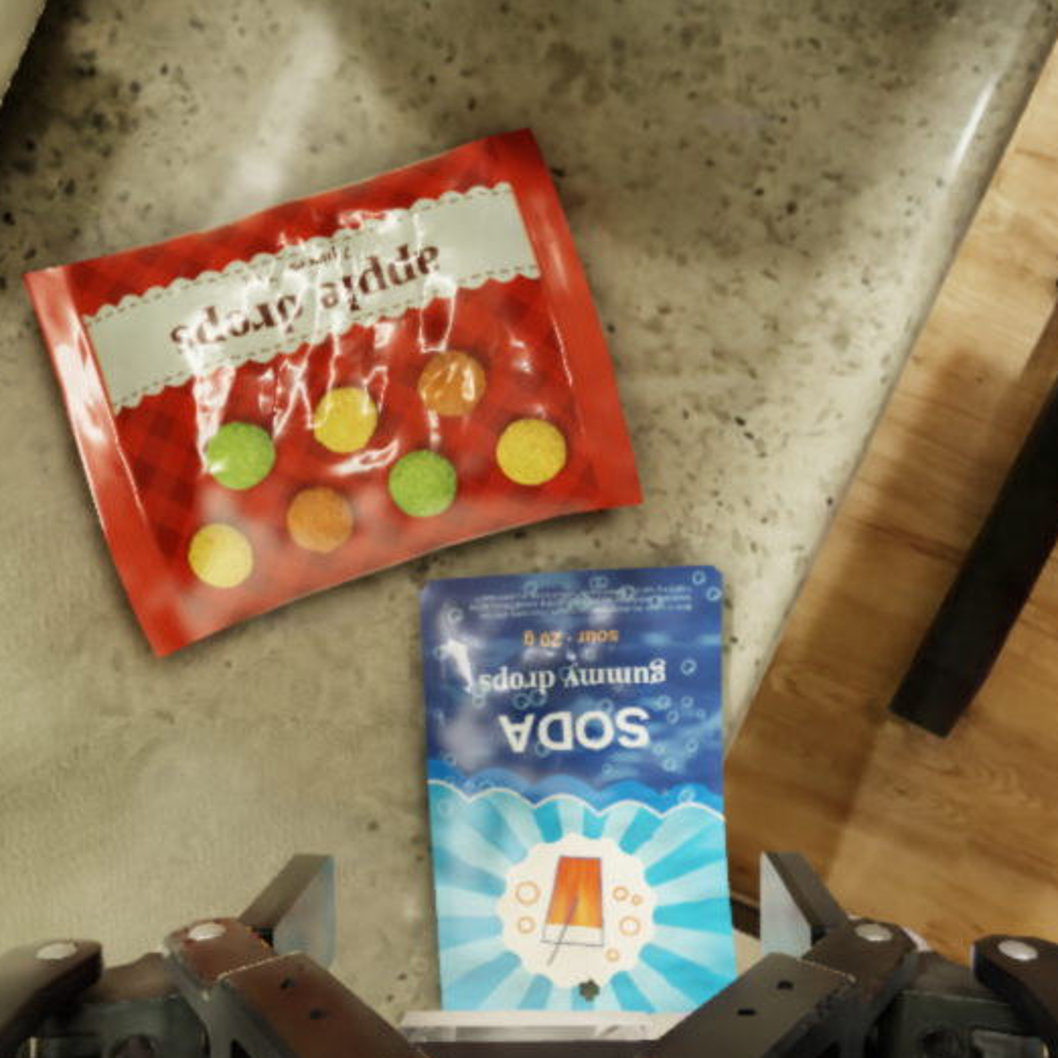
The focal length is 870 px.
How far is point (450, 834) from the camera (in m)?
0.232
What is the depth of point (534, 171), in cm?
22.5
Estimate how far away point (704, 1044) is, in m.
0.092
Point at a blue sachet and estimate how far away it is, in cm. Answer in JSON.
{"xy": [532, 793], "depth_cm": 23.1}
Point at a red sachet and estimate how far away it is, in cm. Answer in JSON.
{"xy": [392, 392], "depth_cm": 21.5}
